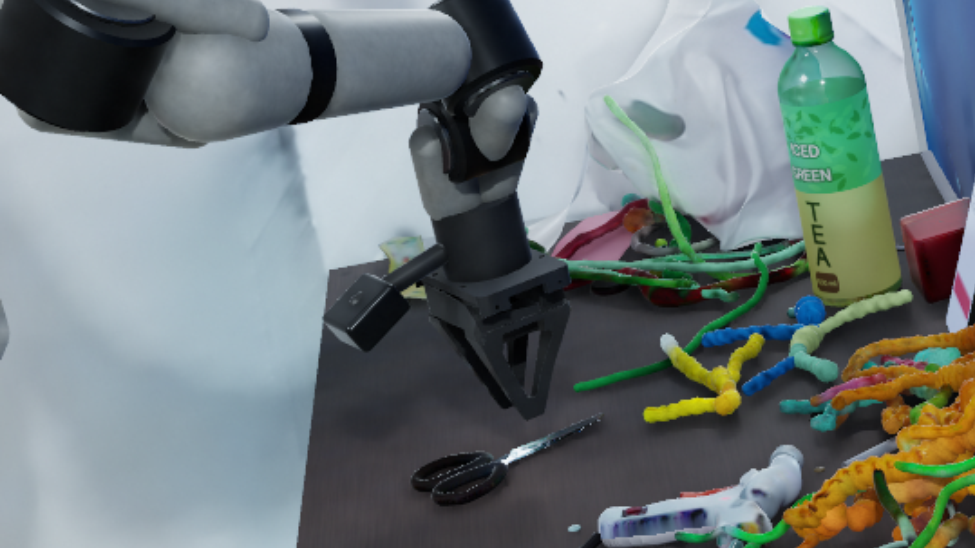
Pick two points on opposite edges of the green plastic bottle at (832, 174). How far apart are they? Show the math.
Real size ~ 6.1 cm
Endpoints: (794, 181), (880, 166)
Size in pixels = sqrt((880 - 794)**2 + (181 - 166)**2) = 87 px
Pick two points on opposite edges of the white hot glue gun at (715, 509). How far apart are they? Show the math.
Real size ~ 12.2 cm
Endpoints: (611, 547), (801, 479)
Size in pixels = sqrt((801 - 611)**2 + (547 - 479)**2) = 202 px
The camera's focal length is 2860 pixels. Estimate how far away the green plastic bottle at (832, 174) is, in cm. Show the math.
Depth = focal length * real size / size in pixels = 2860 * 6.1 / 87 = 200.5 cm
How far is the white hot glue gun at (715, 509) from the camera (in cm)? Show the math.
Depth = focal length * real size / size in pixels = 2860 * 12.2 / 202 = 172.7 cm
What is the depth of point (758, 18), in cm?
216.5
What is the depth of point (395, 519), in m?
1.827
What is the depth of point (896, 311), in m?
1.993
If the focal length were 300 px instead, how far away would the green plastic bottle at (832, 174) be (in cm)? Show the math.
Depth = focal length * real size / size in pixels = 300 * 6.1 / 87 = 21.0 cm
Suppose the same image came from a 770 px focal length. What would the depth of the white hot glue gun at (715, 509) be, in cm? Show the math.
Depth = focal length * real size / size in pixels = 770 * 12.2 / 202 = 46.5 cm
